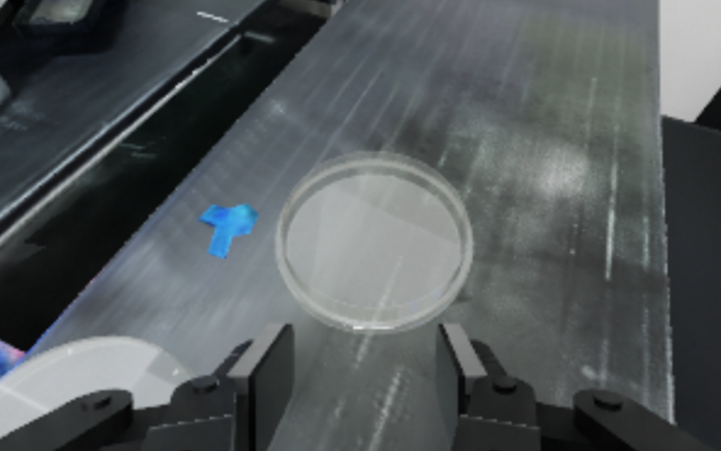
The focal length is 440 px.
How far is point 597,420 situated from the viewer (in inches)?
3.11

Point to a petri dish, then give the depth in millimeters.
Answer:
[388, 242], 216 millimeters

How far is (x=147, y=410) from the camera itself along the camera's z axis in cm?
9.7

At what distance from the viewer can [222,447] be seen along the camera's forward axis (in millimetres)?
67

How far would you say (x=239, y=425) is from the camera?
97 millimetres

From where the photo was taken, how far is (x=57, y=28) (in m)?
0.28
